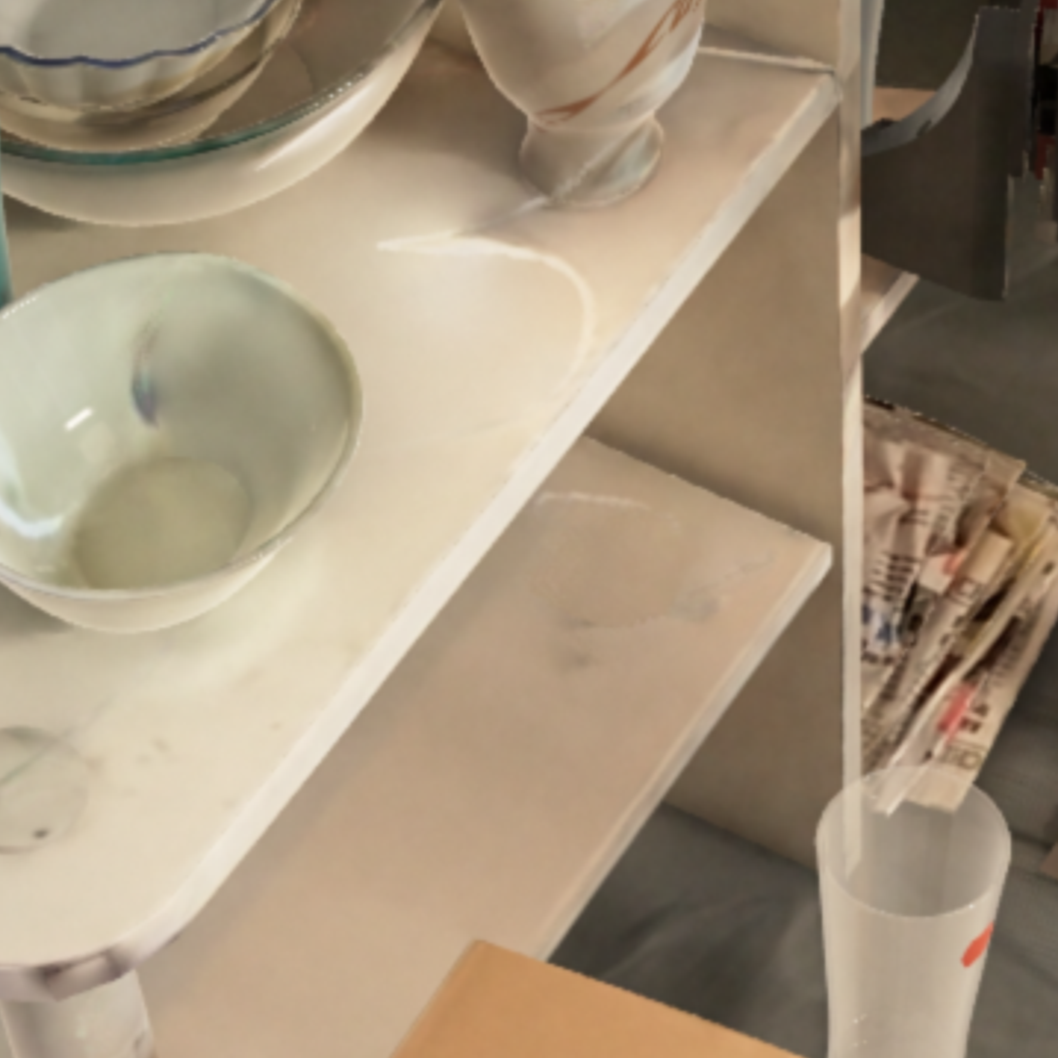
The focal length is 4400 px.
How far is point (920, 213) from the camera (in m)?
1.34
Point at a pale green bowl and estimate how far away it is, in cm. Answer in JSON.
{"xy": [195, 425], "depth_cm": 115.5}
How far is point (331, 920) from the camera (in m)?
1.32
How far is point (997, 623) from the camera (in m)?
1.63
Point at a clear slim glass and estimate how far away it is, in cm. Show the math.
Location: (938, 906)
Edge pixels: (822, 921), (986, 953)
Size in the image = sqrt((986 - 822)**2 + (953 - 921)**2) = 167 px
True size ~ 5.4 cm
Depth = focal length * true size / size in the image = 4400 * 5.4 / 167 = 142.3 cm
